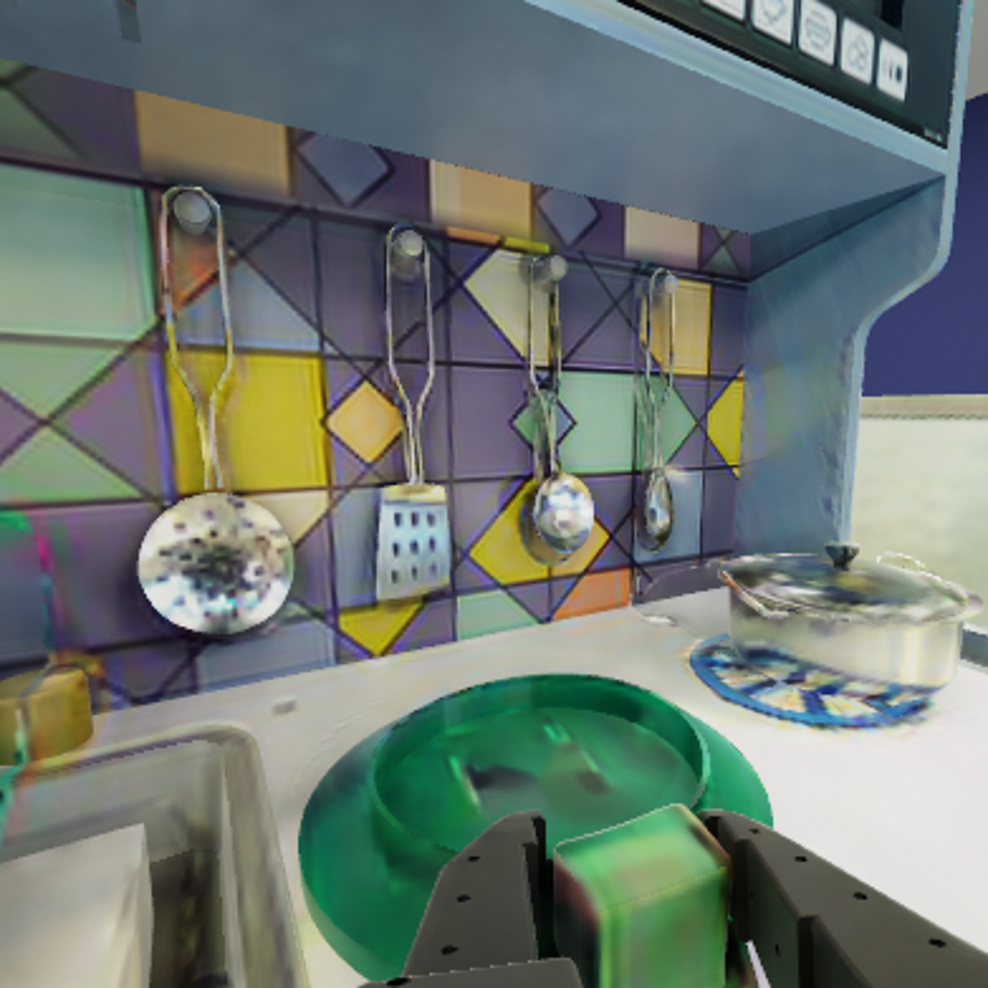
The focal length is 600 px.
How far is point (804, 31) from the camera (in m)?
0.201
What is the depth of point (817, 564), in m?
0.264
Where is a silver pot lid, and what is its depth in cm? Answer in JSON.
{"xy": [792, 582], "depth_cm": 24.0}
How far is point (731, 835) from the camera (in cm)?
9.0
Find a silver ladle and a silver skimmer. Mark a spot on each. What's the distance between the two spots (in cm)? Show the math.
Silver ladle: at (562, 511), depth ≈ 29.4 cm
Silver skimmer: at (190, 547), depth ≈ 21.0 cm
Gap in the image plane ≈ 12.9 cm
Depth gap = 29.4 - 21.0 = 8.4 cm
Straight-line distance = √(gap in the image plane² + depth gap²) = √(12.9² + 8.4²) = 15.4 cm
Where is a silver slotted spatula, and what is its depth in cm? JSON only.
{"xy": [413, 572], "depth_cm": 24.7}
